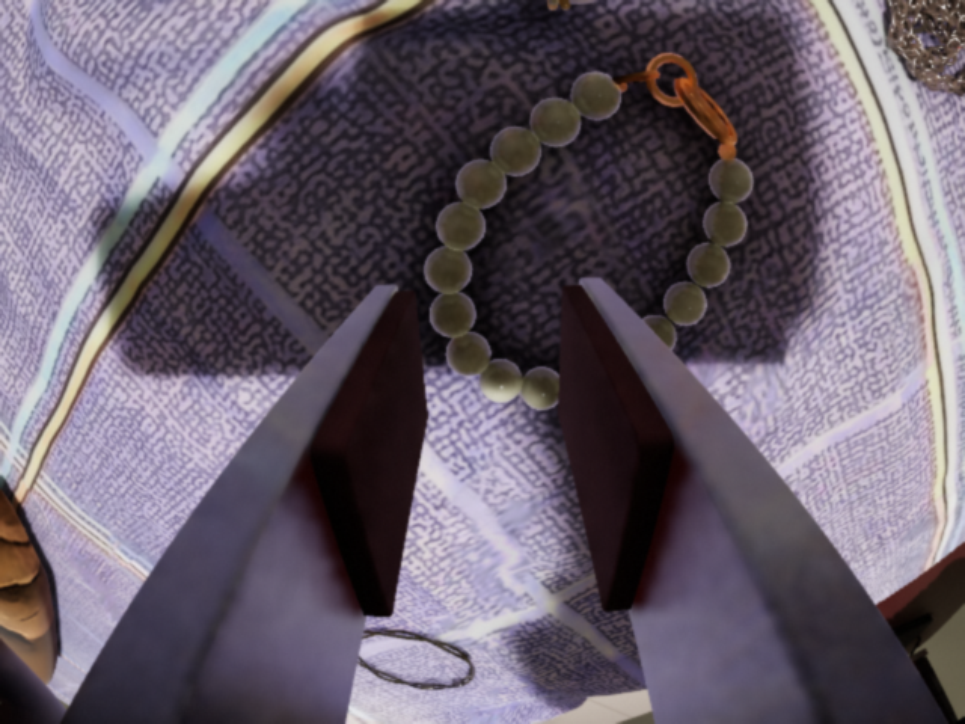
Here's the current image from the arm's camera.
Measured left/right from the fingertips, the surface at column 879, row 513 sits 0.145 metres to the right.
Measured left/right from the fingertips, the beaded bracelet seen at column 736, row 186 sits 0.048 metres to the right.
Measured left/right from the fingertips, the surface at column 261, row 127 sits 0.047 metres to the left.
Measured left/right from the fingertips, the thin bangle seen at column 389, row 632 sits 0.036 metres to the left.
Measured left/right from the fingertips, the surface at column 768, row 275 sits 0.066 metres to the right.
Per the wrist feed, pointing the jaws at the thin bangle seen at column 389, row 632 needs a move down.
